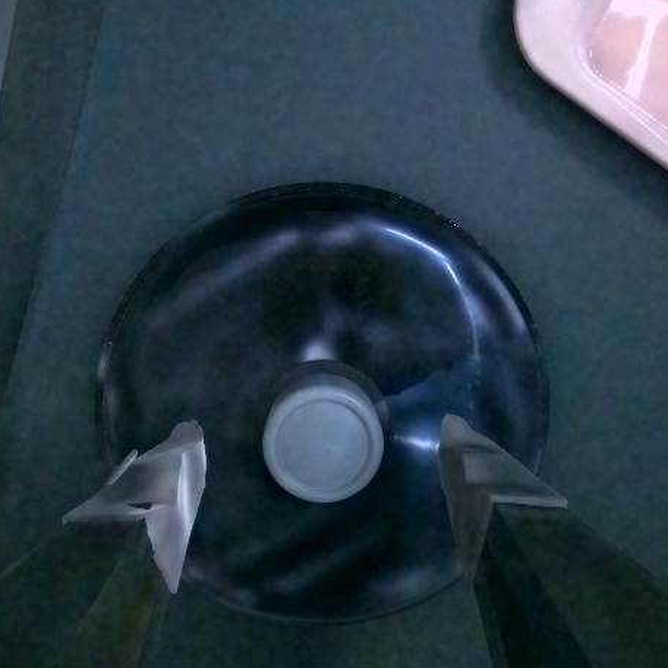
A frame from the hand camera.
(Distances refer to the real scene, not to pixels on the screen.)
distance the spot at pixel <76, 342> and the spot at pixel <393, 453>
Round it. Tell me briefly.
Answer:
~0.09 m
Is the spot at pixel <172, 504> farther from the camera than the spot at pixel <24, 394>?
Answer:
No.
What distance is the spot at pixel <76, 342> from the camera at? Round it. Tell me briefly.
Answer:
0.14 m, roughly.
distance the spot at pixel <24, 394> and the spot at pixel <396, 106>
Round it. Tell me briefly.
Answer:
Roughly 0.12 m.
